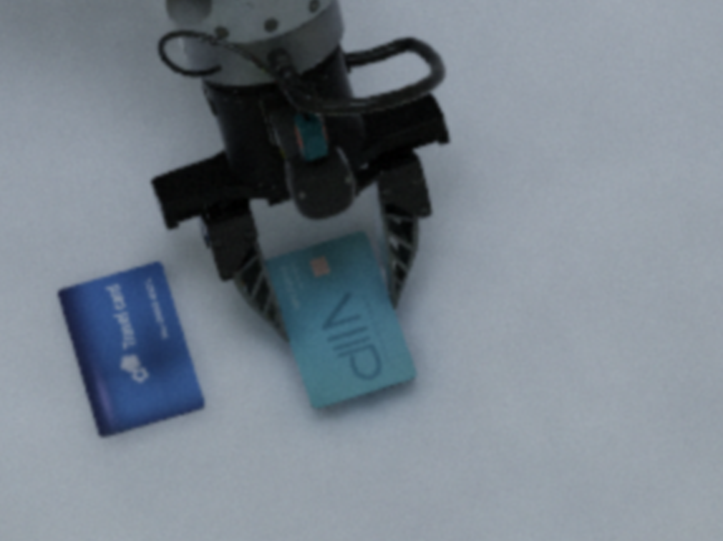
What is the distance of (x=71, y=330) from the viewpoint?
201.7cm

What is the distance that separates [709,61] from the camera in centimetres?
207.0

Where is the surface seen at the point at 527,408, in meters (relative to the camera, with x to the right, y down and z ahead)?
(0.081, 0.068, 1.985)

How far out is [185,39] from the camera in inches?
74.07

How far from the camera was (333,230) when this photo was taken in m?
2.037

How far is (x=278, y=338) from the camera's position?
2.011 meters

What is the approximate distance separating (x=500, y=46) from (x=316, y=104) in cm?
27.9

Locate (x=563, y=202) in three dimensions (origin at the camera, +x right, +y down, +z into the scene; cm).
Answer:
(10.1, -3.4, 203.7)

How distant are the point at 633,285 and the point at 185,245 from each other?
226mm

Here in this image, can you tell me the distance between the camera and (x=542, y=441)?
1976mm

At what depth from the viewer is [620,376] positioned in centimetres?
199.0

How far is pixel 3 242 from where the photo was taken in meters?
2.045

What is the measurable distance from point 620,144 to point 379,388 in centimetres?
18.8

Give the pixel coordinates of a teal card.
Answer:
[328, 283]

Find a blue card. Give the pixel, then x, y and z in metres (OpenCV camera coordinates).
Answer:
[137, 343], at (-0.111, 0.036, 2.011)
